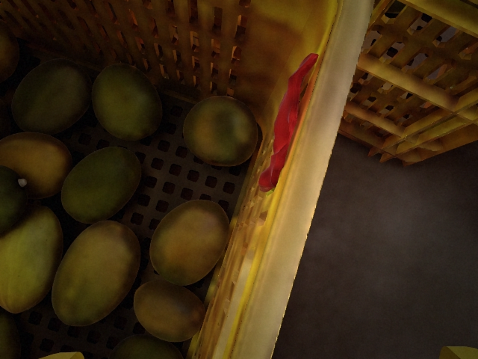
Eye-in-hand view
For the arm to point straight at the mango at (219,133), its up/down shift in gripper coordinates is 2.6cm down.
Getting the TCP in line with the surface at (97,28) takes 12.6cm left and 5.8cm up.
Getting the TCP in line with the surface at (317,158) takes 2.3cm right and 1.7cm up.
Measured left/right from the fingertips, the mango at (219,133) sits 3.0cm left.
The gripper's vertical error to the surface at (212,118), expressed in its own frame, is 1.5cm down.
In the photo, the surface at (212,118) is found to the left of the gripper.
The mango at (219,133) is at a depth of 35.4cm.
